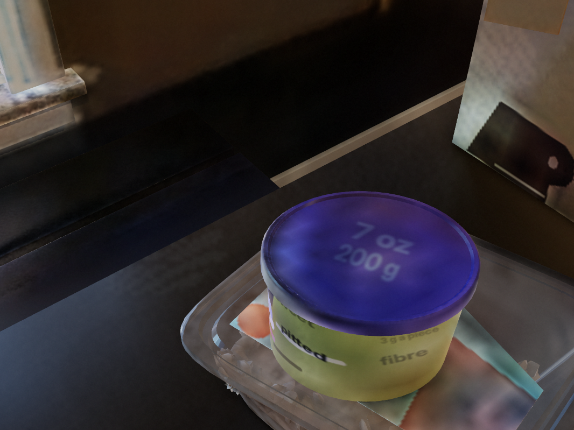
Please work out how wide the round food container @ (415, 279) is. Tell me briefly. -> Probably around 9.4 centimetres.
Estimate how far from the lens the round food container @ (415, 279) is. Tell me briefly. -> 29.7 centimetres, roughly.
